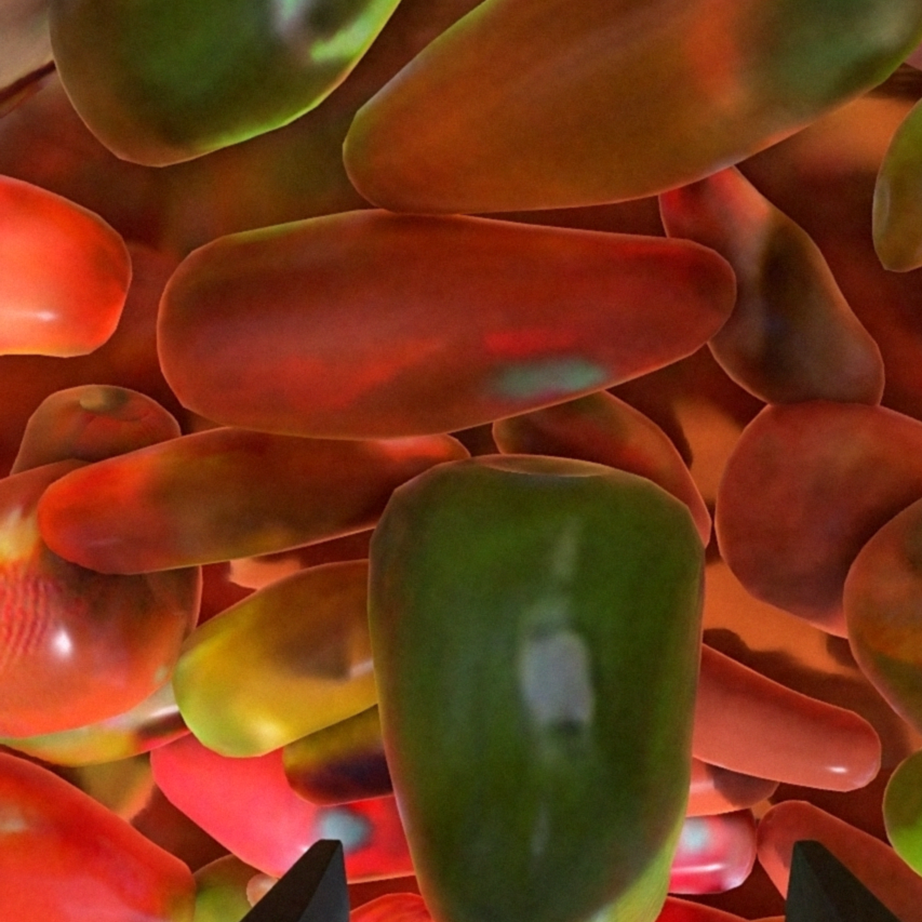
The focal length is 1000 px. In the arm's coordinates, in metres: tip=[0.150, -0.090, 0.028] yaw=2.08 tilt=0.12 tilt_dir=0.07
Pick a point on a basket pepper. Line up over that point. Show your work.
Basket pepper: pixel (299, 301)
Where the gripper would land: (576, 682)
Offset right in the picture ≈ -0.035 m
Offset up in the picture ≈ 0.064 m
Picture right, in the arm's axes = (cos(yaw), sin(yaw)) = (cos(2.08), sin(2.08)) = (-0.487, 0.873)
Picture up, in the arm's axes = (-sin(yaw), cos(yaw)) = (-0.873, -0.487)
Move = offset right * picture right + offset up * picture up = -0.035 * (-0.487, 0.873) + 0.064 * (-0.873, -0.487) = (-0.039, -0.062) m
Target = tip + move = (0.150, -0.090) + (-0.039, -0.062) = (0.111, -0.152) m
Length of the move = sqrt((-0.039)^2 + (-0.062)^2) = 0.073 m
Lined up to begin with (within 0.02 m)? 0.073 >= 0.02, so no
